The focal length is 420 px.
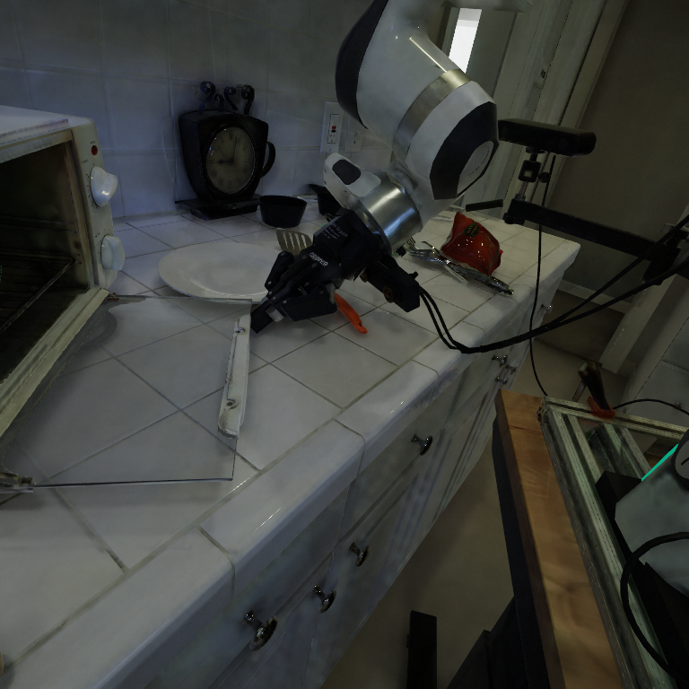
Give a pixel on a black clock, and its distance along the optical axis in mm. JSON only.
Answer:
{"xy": [230, 168], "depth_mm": 829}

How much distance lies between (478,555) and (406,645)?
1.243ft

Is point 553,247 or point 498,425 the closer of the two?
point 498,425

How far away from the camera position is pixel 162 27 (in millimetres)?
685

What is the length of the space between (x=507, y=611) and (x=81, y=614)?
0.580 meters

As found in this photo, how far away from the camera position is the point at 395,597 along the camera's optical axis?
1.187 metres

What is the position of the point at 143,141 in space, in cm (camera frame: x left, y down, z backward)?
(34.9, -35.2, -73.7)

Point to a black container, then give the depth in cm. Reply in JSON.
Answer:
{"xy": [293, 207], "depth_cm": 84.3}

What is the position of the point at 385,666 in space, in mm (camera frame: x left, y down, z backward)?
(-100, 789, -1042)

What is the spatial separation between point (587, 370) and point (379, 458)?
1.306 feet

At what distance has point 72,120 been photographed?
16.44 inches

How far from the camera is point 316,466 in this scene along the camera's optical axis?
1.167 ft

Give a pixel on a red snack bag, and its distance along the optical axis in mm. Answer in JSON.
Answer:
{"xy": [480, 250], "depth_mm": 789}

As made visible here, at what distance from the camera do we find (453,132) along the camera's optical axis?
0.378 meters

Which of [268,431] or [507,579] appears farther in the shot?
[507,579]

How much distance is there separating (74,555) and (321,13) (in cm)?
107.5

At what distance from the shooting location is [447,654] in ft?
3.559

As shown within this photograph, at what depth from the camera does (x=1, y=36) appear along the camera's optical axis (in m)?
0.543

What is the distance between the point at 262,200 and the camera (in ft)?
2.910

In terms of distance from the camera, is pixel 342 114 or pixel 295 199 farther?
pixel 342 114
